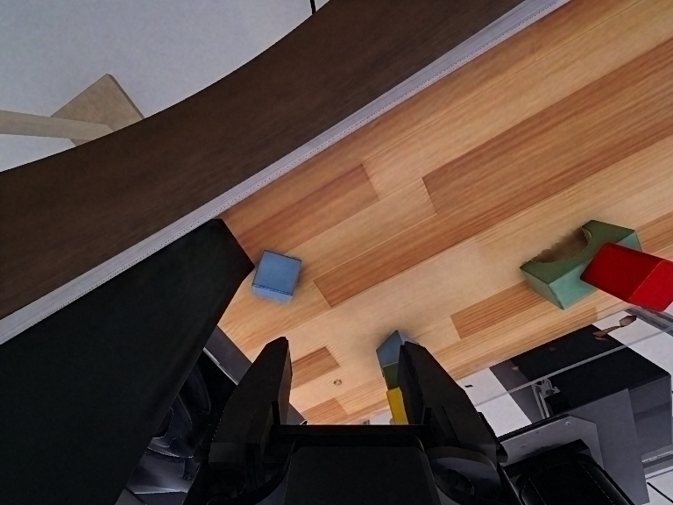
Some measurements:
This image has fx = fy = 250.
grip width for the blue block at (272, 280)	29 millimeters.
distant one of the green arch block at (544, 282), the red cube at (626, 268)	The green arch block.
